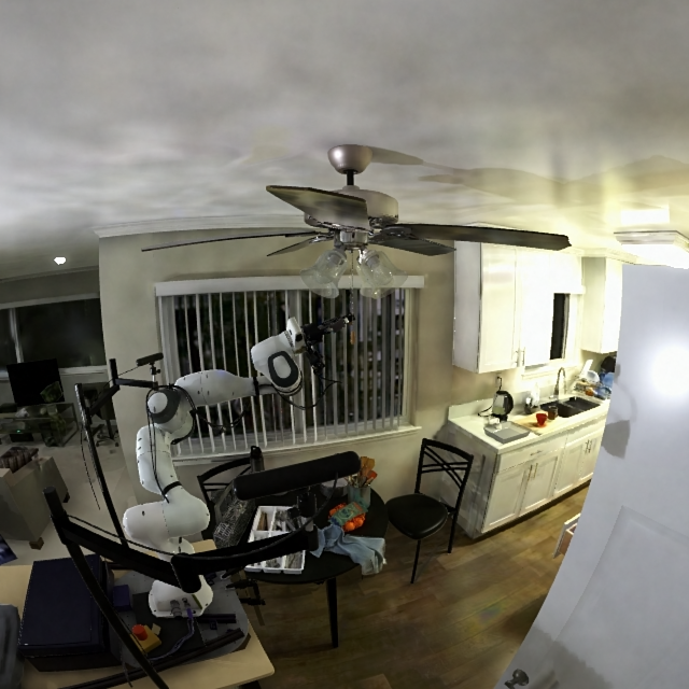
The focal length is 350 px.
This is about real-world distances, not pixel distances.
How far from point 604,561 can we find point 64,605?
142.2 cm

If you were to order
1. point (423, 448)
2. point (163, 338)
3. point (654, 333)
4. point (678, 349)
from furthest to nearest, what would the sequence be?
point (423, 448) > point (163, 338) > point (654, 333) > point (678, 349)

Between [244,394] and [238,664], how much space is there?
86.5 centimetres

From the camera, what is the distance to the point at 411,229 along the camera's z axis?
3.072ft

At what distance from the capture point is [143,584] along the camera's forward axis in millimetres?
918

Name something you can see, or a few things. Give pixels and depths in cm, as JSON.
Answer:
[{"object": "white cutlery tray", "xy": [270, 510], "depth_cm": 181.7}, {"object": "light blue towel", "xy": [374, 556], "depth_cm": 148.3}, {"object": "black chair", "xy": [418, 522], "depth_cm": 209.5}, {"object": "ceiling fan blades", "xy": [397, 235], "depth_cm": 100.9}, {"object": "window blinds", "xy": [276, 282], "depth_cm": 212.0}]

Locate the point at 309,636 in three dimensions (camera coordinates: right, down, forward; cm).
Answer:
(-20.8, 173.9, 159.8)

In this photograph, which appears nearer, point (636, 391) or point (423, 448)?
point (636, 391)

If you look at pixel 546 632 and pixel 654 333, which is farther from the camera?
pixel 546 632

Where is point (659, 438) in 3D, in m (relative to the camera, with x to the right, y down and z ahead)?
(0.529, 0.158, 0.413)

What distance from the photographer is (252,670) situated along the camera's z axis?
26.19 inches

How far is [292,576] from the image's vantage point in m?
1.344

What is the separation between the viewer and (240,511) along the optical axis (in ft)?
5.299

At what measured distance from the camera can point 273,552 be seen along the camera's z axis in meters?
0.429

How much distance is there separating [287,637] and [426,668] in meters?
0.827

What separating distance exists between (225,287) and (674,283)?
2072 mm

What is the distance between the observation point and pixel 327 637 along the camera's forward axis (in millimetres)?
1594

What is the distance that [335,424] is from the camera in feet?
8.354
